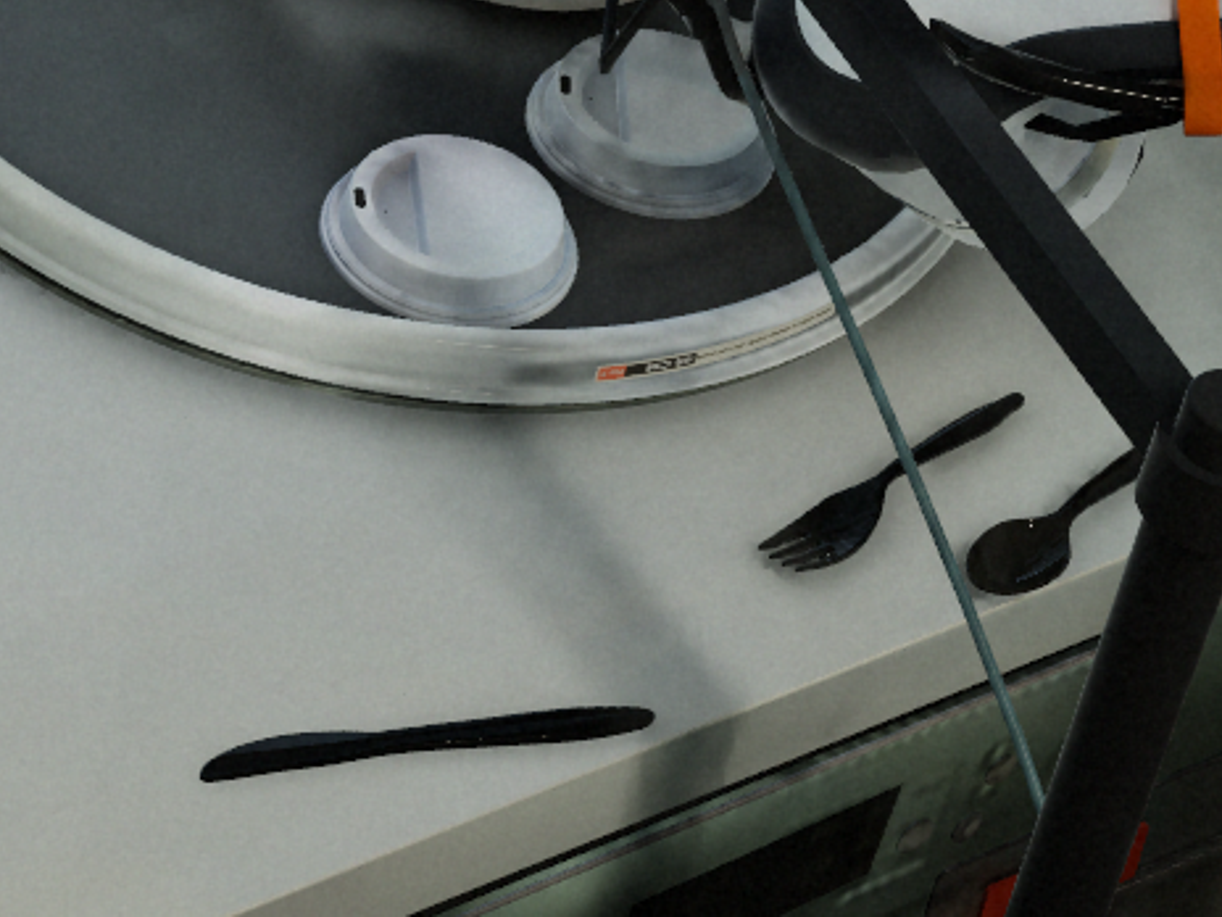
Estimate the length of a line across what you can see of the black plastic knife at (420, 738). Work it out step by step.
Actual size ≈ 15.7 cm
Endpoints: (205, 763), (652, 713)
Size in pixels = √((652 - 205)² + (763 - 713)²) = 450 px
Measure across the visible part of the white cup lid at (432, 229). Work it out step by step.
Actual size ≈ 9.1 cm
Endpoints: (319, 221), (574, 239)
Size in pixels = √((574 - 319)² + (239 - 221)²) = 256 px
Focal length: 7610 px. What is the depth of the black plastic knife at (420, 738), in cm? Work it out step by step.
Depth = focal length × actual size / size in pixels = 7610 × 15.7 / 450 = 265.5 cm
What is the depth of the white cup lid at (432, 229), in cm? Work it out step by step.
Depth = focal length × actual size / size in pixels = 7610 × 9.1 / 256 = 270.5 cm
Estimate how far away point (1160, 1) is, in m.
2.488
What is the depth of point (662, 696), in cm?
255.2
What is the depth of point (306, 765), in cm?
249.4
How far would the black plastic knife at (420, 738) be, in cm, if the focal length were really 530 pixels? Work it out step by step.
Depth = focal length × actual size / size in pixels = 530 × 15.7 / 450 = 18.5 cm
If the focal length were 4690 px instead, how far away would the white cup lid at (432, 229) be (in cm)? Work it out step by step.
Depth = focal length × actual size / size in pixels = 4690 × 9.1 / 256 = 166.7 cm
